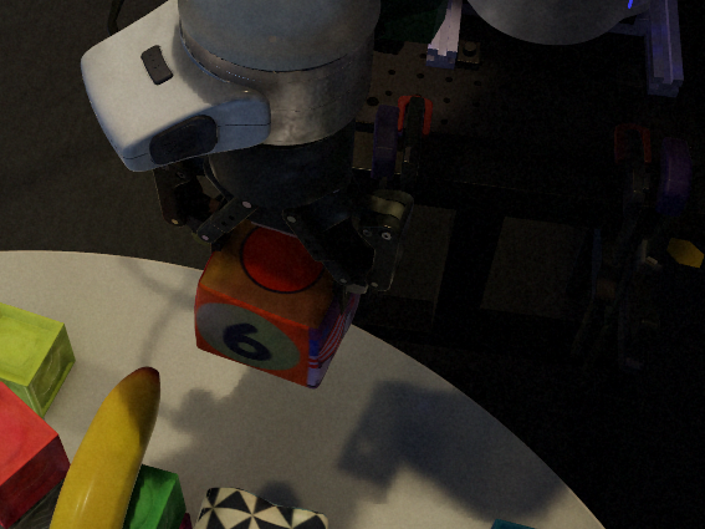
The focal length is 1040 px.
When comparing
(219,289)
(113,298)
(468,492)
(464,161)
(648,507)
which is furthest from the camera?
(648,507)

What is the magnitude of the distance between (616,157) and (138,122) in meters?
0.525

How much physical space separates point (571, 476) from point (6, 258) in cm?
98.8

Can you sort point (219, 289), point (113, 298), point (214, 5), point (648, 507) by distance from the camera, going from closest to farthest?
1. point (214, 5)
2. point (219, 289)
3. point (113, 298)
4. point (648, 507)

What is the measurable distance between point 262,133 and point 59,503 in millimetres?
252

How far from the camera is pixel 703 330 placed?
1.704 meters

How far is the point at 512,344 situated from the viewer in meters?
1.524

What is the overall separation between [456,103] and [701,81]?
23.4 cm

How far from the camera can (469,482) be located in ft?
2.413

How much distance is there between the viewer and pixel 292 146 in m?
0.473

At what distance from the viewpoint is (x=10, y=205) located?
5.830 ft

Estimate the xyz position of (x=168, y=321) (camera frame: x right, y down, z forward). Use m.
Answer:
(-0.142, 0.044, 0.798)

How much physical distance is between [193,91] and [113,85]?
1.49 inches

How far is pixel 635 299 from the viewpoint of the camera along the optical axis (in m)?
0.855

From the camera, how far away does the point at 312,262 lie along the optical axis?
1.982 feet

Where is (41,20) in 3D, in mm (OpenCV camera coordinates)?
(-622, -487, 2049)

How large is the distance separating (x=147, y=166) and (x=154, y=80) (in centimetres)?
3.7

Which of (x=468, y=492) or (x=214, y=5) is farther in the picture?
(x=468, y=492)

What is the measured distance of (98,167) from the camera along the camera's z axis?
6.026ft

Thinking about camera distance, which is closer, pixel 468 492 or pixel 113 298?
pixel 468 492

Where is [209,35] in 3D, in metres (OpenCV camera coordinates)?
(-0.059, -0.094, 0.421)

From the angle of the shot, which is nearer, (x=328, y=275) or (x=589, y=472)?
(x=328, y=275)

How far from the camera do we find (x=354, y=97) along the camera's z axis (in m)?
0.461
